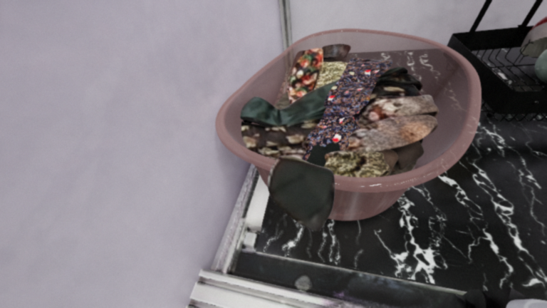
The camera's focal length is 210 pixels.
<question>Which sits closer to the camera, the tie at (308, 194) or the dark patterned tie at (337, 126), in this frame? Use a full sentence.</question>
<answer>Depth-wise, of the tie at (308, 194) and the dark patterned tie at (337, 126), the nearer is the tie.</answer>
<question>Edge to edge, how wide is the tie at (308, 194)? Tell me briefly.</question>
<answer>In reality, the tie at (308, 194) is 73 millimetres wide.</answer>
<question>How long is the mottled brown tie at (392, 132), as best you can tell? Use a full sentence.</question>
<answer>Based on the photo, the length of the mottled brown tie at (392, 132) is estimated at 128 millimetres.</answer>
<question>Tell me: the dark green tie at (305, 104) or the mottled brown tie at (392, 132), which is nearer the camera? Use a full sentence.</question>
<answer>Between the dark green tie at (305, 104) and the mottled brown tie at (392, 132), the one closer to the camera is the mottled brown tie.</answer>
